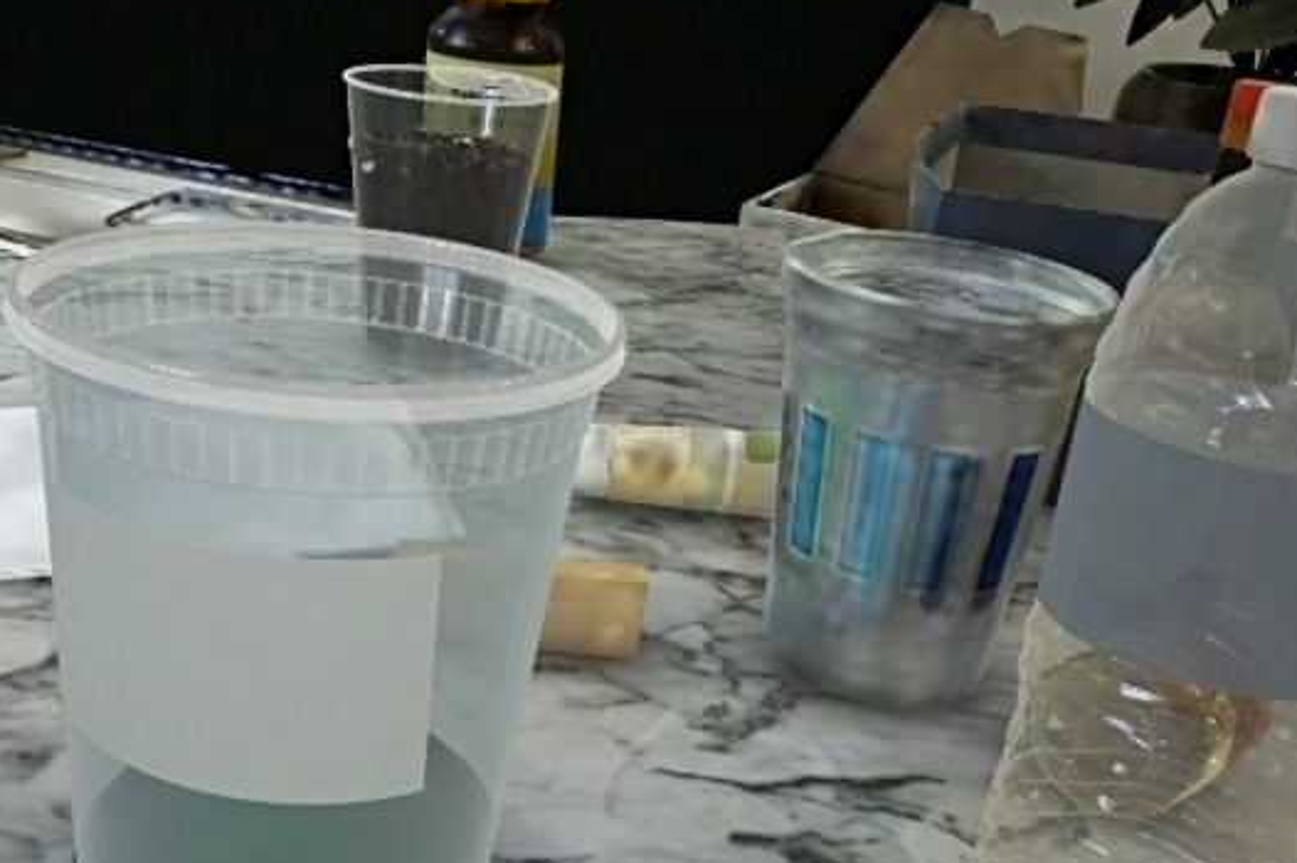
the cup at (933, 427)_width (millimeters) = 77
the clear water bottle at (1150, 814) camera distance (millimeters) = 313
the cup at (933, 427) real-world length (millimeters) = 144
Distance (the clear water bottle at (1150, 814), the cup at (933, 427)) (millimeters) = 154
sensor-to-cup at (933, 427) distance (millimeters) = 447
